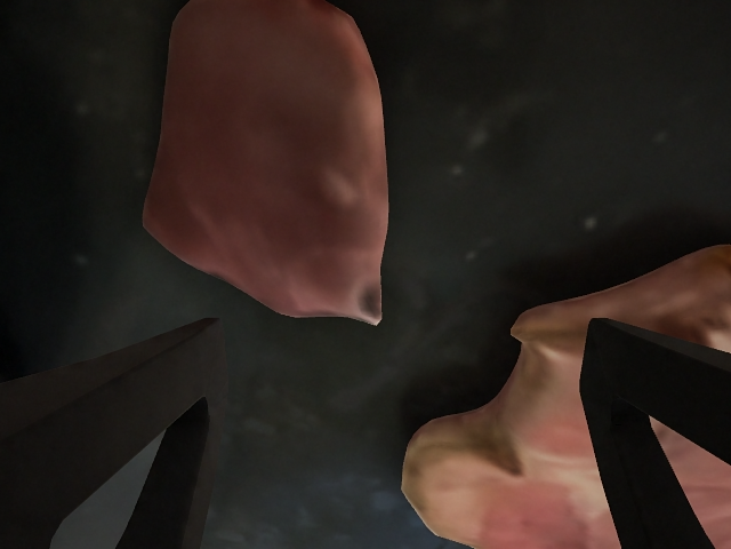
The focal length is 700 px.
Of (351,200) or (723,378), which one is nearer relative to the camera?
(723,378)

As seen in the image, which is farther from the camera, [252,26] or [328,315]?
[328,315]

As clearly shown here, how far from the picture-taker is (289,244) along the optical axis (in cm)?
11.3

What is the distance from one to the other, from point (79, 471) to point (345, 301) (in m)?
0.060

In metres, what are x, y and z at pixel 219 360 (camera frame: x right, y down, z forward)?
(-0.023, 0.014, 0.113)

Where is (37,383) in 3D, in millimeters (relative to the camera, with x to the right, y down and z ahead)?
(-32, 11, 68)

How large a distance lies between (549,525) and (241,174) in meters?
0.117

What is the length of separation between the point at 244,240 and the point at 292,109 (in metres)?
0.026

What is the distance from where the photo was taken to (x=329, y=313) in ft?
0.411

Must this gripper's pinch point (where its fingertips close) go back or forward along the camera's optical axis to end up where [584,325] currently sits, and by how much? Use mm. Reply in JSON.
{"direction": "forward", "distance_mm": 24}

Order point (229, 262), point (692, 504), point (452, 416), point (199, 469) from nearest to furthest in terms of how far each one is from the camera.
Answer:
point (199, 469), point (229, 262), point (692, 504), point (452, 416)

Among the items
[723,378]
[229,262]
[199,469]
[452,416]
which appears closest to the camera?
[723,378]

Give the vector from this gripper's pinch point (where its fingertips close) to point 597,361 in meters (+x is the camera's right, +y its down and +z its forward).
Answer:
(0.030, 0.001, -0.008)

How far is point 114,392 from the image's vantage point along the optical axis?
70mm

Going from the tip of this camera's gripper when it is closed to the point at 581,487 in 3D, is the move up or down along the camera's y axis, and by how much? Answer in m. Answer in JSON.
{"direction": "down", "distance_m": 0.035}

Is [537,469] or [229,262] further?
[537,469]

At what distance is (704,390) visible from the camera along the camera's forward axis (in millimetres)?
78

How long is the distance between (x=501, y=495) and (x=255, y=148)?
10.6 centimetres

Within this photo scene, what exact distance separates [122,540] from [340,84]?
68 millimetres

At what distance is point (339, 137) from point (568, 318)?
0.069m

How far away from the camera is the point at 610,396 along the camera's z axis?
0.105m

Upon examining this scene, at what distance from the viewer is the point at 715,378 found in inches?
2.98

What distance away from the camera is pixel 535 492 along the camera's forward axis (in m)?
0.164

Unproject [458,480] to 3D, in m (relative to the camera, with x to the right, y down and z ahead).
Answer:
(0.022, 0.049, 0.167)

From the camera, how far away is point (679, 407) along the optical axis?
0.084 metres

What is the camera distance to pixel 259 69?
10.3cm

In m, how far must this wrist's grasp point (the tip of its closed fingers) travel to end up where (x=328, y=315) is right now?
0.017
